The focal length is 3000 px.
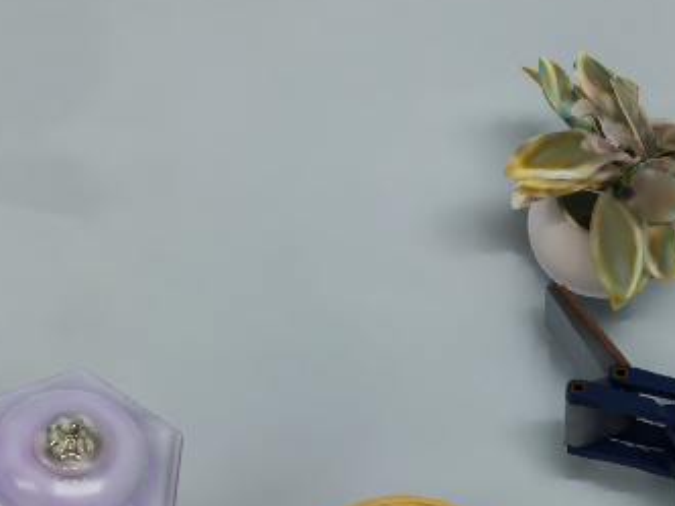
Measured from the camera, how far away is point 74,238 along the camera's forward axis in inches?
47.99

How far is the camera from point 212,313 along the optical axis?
1.208 metres

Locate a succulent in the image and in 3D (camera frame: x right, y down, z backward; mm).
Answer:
(641,200), at (119, -21, -1183)

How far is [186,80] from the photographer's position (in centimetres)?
126.9

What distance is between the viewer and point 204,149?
125.1cm

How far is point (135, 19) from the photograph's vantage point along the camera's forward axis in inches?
50.50

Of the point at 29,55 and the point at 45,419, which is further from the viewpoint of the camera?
the point at 29,55

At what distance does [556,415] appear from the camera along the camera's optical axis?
120.1 cm

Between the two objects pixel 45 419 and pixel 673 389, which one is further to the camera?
pixel 673 389

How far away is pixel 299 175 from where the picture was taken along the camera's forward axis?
4.098 ft

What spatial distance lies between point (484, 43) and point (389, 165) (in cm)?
7.9

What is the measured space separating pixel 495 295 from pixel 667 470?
12.1 centimetres

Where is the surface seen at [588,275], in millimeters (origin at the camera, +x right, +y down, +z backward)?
(101, 9, -1211)

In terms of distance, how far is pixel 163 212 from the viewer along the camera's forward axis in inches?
48.47

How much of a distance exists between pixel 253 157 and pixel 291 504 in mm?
164

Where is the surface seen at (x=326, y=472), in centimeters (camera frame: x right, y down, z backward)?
(-0.4, 8.6, -117.5)

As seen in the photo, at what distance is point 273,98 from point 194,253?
86 millimetres

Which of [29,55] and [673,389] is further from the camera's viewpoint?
[29,55]
